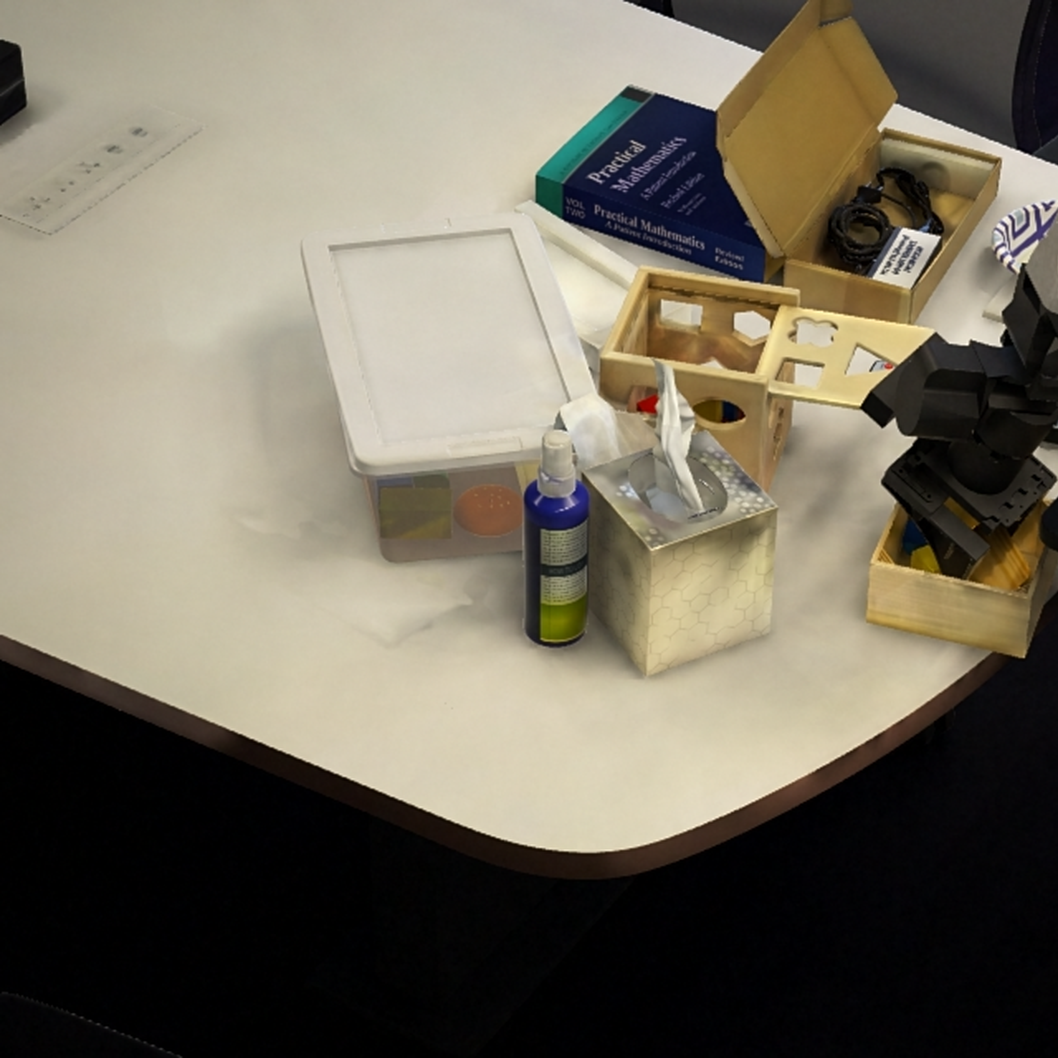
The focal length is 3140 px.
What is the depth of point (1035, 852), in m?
3.40
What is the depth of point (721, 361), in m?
2.68
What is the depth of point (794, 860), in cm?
336.8
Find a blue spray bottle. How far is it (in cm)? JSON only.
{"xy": [567, 577], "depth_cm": 242.8}
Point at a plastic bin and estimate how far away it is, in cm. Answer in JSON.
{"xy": [445, 509], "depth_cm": 250.5}
